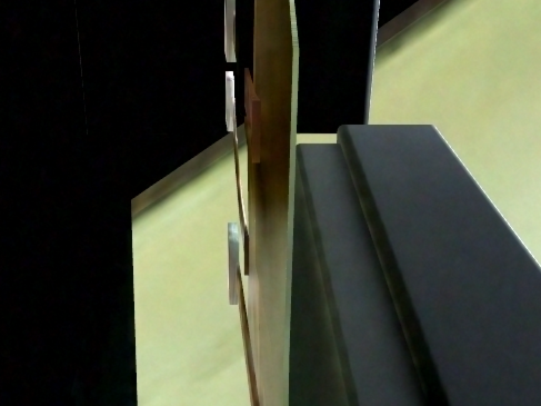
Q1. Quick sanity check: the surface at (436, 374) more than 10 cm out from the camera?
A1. No.

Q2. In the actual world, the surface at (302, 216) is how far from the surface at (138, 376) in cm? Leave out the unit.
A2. 20.6

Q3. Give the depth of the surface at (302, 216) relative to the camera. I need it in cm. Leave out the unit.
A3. 6.7

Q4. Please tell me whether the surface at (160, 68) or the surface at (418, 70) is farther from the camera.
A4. surface at (418, 70)

